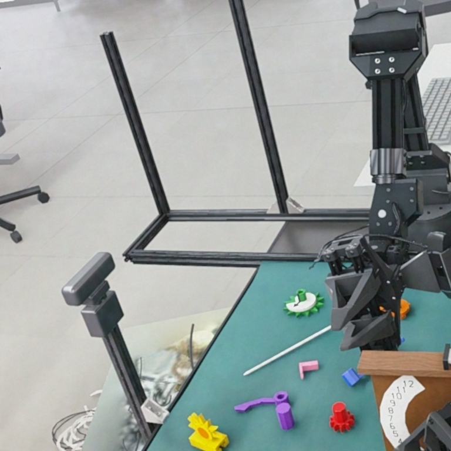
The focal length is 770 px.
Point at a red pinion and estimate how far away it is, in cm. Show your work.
Pixel: (340, 413)
Endpoints: (332, 409), (349, 429)
Apparent span = √((349 − 332)² + (429 − 409)²) = 26 px
Physical span ≈ 3.6 cm
Depth = focal length × physical span ÷ apparent span = 770 × 3.6 ÷ 26 = 106.6 cm
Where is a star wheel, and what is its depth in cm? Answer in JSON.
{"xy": [310, 300], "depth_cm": 130.2}
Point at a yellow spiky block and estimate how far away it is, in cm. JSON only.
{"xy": [209, 437], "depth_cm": 105.8}
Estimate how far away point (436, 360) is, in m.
0.734
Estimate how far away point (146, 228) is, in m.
1.635
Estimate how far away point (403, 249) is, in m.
1.006
